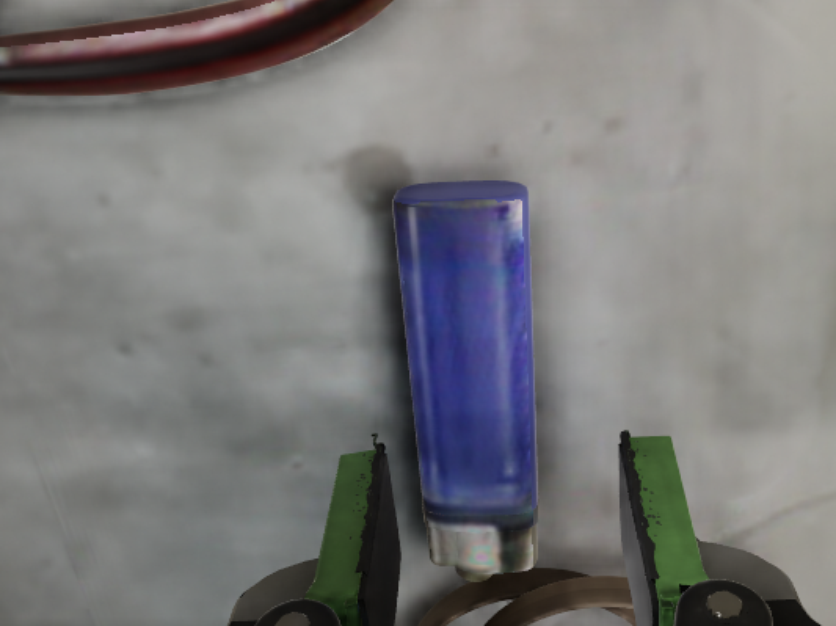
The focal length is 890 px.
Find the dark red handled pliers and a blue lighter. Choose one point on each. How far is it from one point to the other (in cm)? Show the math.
Dark red handled pliers: at (76, 57), depth ≈ 14.0 cm
Blue lighter: at (496, 531), depth ≈ 17.9 cm
Difference in the image plane ≈ 10.8 cm
Depth difference = 17.9 − 14.0 = 3.9 cm
Straight-line distance = √(difference in the image plane² + depth difference²) = √(10.8² + 3.9²) = 11.5 cm
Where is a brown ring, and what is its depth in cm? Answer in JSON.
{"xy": [526, 606], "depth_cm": 18.7}
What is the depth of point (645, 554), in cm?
12.6
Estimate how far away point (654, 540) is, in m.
0.129
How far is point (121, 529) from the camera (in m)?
0.195
